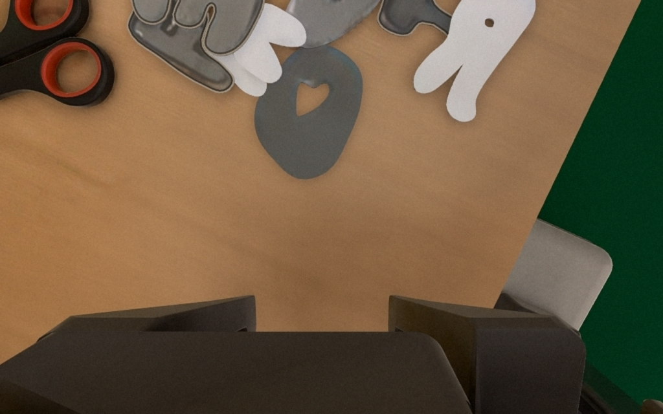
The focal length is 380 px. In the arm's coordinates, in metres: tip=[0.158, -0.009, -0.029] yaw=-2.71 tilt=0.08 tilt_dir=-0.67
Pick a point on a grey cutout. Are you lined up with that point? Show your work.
Grey cutout: pixel (327, 136)
Where the gripper would land: (329, 263)
Gap right in the picture ≈ -0.001 m
Gap up in the picture ≈ 0.070 m
Picture right, in the arm's axes = (cos(yaw), sin(yaw)) = (cos(-2.71), sin(-2.71)) = (-0.908, -0.418)
Picture up, in the arm's axes = (-sin(yaw), cos(yaw)) = (0.418, -0.908)
Move = gap right × picture right + gap up × picture up = -0.001 × (-0.908, -0.418) + 0.070 × (0.418, -0.908) = (0.030, -0.063) m
New position = tip + move = (0.158, -0.009) + (0.030, -0.063) = (0.188, -0.072) m
Distance to move = √(0.030² + (-0.063)²) = 0.070 m
Lined up (within 0.02 m)? 0.070 ≥ 0.02, so no
